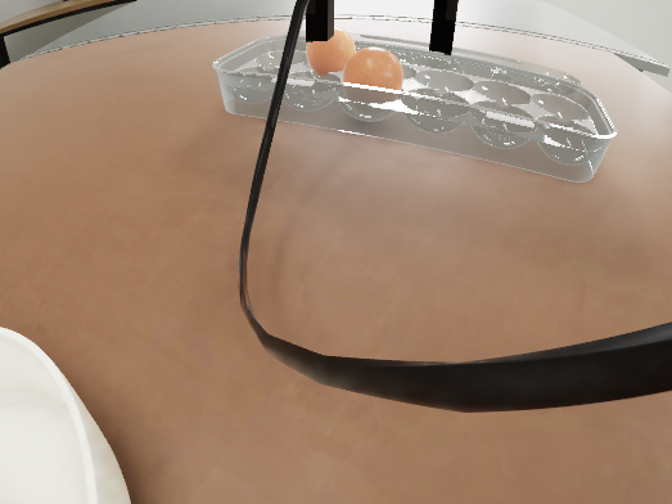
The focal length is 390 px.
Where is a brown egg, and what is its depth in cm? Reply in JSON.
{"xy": [371, 67], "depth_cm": 23.0}
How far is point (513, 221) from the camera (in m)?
0.19
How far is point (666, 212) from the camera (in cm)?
20.5
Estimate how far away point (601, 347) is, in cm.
2.0
